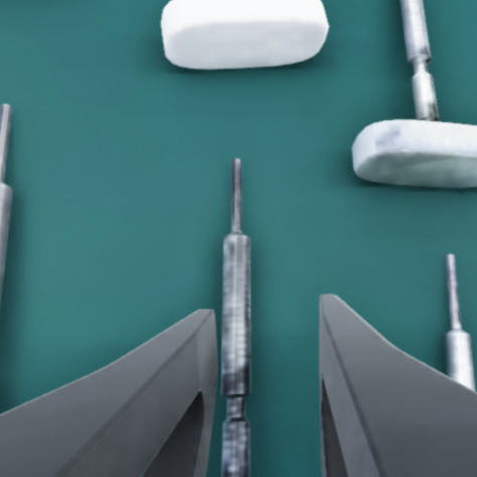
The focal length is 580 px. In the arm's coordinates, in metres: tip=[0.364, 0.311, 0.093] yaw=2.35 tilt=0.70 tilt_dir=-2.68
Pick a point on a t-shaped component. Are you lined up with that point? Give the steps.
T-shaped component: pixel (235, 36)
Where the gripper would land, going straight down: (248, 336)
Offset right in the picture ~ -0.007 m
Offset up in the picture ~ 0.063 m
Picture right, in the arm's axes = (cos(yaw), sin(yaw)) = (cos(2.35), sin(2.35)) = (-0.703, 0.711)
Picture up, in the arm's axes = (-sin(yaw), cos(yaw)) = (-0.711, -0.703)
Move = offset right * picture right + offset up * picture up = -0.007 * (-0.703, 0.711) + 0.063 * (-0.711, -0.703) = (-0.040, -0.049) m
Target = tip + move = (0.364, 0.311) + (-0.040, -0.049) = (0.324, 0.262) m
Length of the move = sqrt((-0.040)**2 + (-0.049)**2) = 0.063 m
Lined up (within 0.02 m)? 0.063 >= 0.02, so no
